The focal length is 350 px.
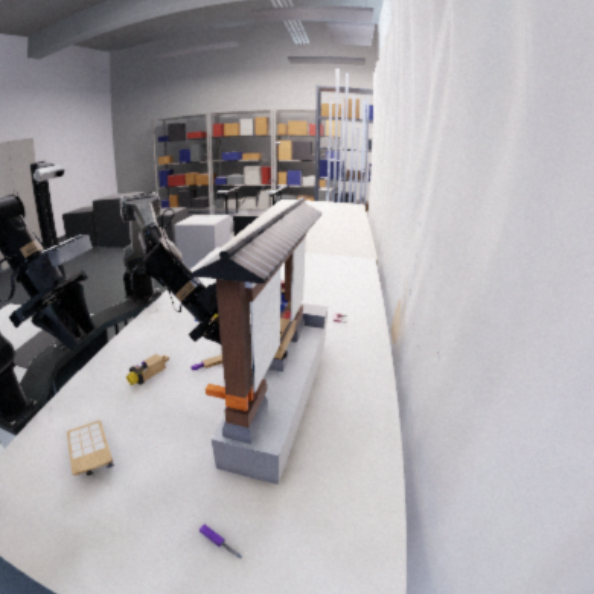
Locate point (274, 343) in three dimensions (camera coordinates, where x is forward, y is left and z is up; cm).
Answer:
(54.4, 3.5, -7.3)

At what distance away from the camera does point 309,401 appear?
682 mm

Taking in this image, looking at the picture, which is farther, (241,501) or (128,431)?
(128,431)

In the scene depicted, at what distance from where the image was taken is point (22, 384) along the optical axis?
62.6 cm

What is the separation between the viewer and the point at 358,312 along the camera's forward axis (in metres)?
1.051

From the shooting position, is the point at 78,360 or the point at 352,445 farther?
the point at 78,360

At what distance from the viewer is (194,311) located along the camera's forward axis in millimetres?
626

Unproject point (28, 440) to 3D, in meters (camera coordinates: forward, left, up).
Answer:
(0.495, 0.526, -0.275)

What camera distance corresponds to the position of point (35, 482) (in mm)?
417

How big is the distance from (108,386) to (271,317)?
45.1cm

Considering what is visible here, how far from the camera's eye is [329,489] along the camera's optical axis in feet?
1.599

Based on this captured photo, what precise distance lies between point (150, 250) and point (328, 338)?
0.505 meters

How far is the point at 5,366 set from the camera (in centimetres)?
50.5

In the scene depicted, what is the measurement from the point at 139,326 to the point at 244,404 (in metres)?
0.604

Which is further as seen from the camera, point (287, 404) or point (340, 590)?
point (287, 404)

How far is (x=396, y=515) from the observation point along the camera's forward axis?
1.446 feet

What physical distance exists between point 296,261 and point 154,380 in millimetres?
410

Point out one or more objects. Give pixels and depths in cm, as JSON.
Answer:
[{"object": "miniature roofed structure", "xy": [271, 430], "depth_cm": 50.6}, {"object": "wooden panel", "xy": [81, 439], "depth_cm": 51.0}]
